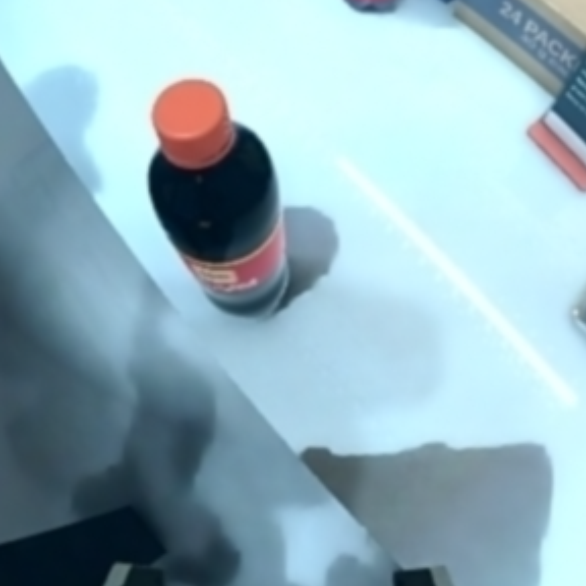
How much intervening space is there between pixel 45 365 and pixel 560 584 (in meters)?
1.221

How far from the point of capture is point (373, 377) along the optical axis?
0.385 m

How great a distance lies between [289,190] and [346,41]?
17.3 centimetres

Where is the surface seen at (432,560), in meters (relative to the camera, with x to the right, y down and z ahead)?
(0.100, 0.197, 0.346)

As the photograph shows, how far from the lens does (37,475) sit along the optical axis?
1159 millimetres

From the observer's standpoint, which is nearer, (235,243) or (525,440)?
(235,243)

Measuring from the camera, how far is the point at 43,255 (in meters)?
1.315

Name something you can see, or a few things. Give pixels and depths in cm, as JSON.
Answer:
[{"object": "dark drink bottle", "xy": [228, 257], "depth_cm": 25.4}]

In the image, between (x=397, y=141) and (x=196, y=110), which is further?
(x=397, y=141)

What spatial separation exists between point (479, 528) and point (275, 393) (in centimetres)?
18.3

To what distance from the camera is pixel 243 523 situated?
3.710 feet

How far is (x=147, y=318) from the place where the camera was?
1.265 m

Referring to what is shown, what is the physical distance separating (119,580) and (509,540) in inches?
12.71

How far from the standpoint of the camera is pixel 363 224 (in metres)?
0.417

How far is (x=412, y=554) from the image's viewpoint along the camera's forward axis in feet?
1.142

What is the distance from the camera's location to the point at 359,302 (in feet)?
1.313

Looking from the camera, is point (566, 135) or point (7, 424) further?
point (7, 424)

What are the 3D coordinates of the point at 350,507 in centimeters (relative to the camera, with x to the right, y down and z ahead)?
(4.1, 15.5, 35.9)
